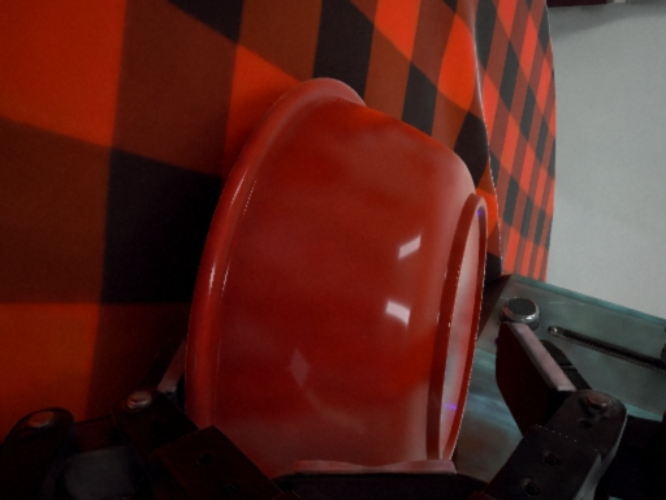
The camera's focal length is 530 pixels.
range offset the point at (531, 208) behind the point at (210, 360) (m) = 0.44
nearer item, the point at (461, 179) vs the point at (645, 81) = point at (461, 179)
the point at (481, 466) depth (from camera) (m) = 0.38
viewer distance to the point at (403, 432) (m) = 0.13
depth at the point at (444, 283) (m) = 0.14
